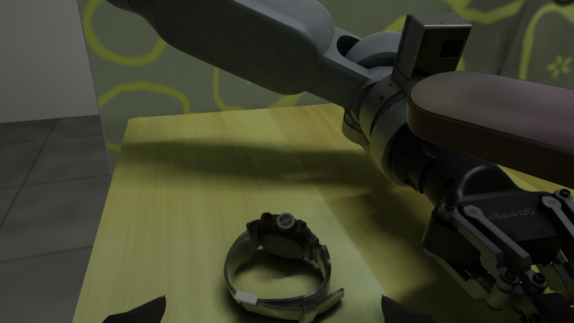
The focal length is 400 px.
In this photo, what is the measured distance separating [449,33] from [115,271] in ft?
0.95

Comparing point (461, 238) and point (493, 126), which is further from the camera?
point (461, 238)

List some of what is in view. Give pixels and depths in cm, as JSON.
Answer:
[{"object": "watch stand", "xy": [537, 133], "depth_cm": 15.4}]

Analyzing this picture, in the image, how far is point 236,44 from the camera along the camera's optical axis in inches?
13.73

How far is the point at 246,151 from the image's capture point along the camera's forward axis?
48.3 cm

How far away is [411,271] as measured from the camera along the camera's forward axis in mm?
295

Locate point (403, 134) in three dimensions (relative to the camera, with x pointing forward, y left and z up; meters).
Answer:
(0.290, -0.084, 0.019)

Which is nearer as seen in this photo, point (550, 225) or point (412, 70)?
point (550, 225)

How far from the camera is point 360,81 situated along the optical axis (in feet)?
1.15

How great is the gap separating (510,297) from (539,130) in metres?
0.09

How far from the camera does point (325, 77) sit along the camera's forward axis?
13.97 inches

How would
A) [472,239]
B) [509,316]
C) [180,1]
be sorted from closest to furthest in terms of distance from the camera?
[472,239], [509,316], [180,1]

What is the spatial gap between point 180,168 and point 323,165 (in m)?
0.16

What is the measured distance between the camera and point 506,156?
16.1cm

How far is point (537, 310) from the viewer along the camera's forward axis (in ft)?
0.63

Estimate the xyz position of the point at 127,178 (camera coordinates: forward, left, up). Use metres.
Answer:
(0.418, 0.167, -0.018)

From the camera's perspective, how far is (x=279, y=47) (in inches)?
13.50

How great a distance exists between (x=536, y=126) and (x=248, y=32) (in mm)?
244
